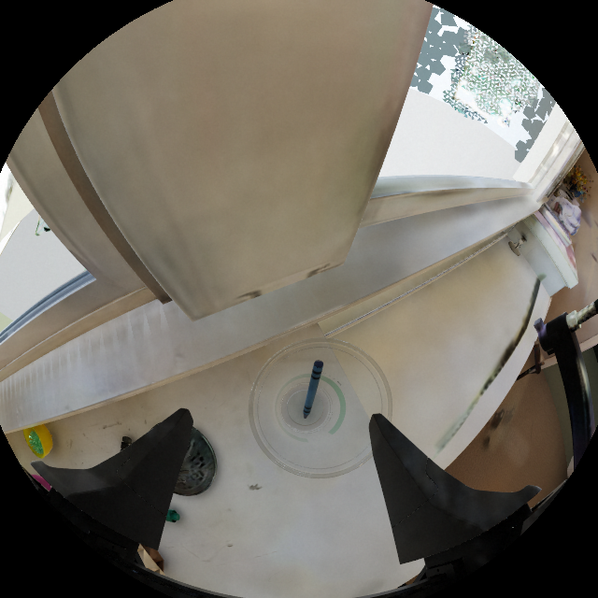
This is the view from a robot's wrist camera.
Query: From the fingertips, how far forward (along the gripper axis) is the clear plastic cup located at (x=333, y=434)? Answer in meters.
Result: Still 0.058 meters.
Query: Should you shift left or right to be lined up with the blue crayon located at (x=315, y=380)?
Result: Right, I think.
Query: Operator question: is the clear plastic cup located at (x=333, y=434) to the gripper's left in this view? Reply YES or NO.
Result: NO.
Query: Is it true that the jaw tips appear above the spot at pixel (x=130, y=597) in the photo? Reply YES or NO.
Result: YES.
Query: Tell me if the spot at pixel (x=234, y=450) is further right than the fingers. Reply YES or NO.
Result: NO.
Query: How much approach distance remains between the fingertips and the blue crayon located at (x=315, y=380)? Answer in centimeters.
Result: 7.6 centimeters forward.
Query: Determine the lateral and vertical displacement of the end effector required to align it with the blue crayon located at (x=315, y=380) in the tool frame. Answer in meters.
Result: It's 0.023 meters right and 0.037 meters down.
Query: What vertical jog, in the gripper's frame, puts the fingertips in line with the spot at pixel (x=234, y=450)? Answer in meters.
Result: Go 0.134 meters down.
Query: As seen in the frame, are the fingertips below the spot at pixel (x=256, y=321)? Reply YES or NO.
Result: YES.
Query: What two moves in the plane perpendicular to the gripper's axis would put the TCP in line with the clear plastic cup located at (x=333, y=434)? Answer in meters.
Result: It's 0.040 meters right and 0.088 meters down.
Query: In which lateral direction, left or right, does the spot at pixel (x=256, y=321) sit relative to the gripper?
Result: Left, judging by the image.
